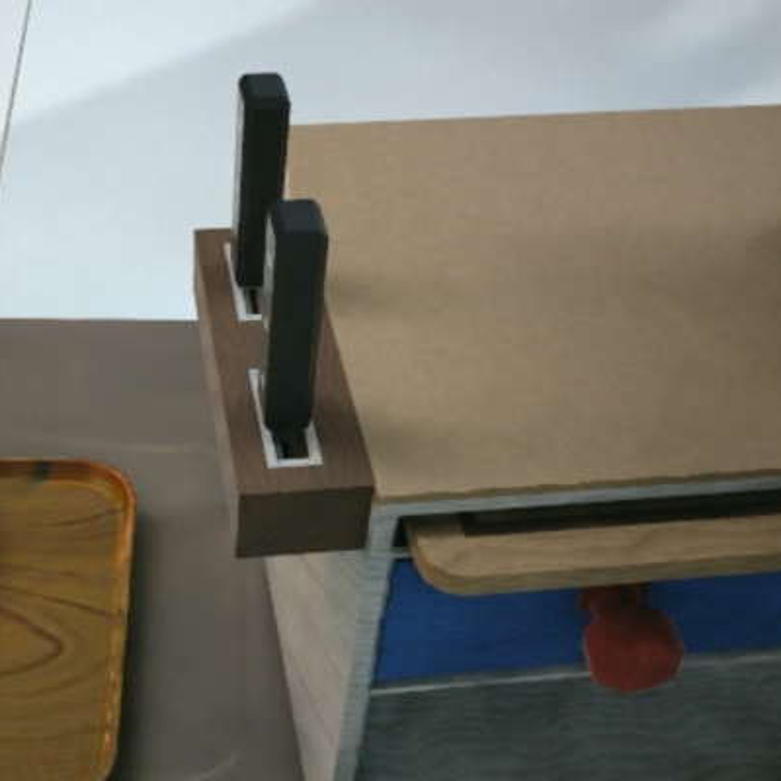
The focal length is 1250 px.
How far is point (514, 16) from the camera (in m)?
1.18
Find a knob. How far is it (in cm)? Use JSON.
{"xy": [623, 637], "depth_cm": 42.0}
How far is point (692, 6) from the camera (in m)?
1.20
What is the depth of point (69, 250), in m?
0.89
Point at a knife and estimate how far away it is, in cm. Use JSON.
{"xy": [286, 270], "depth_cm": 37.1}
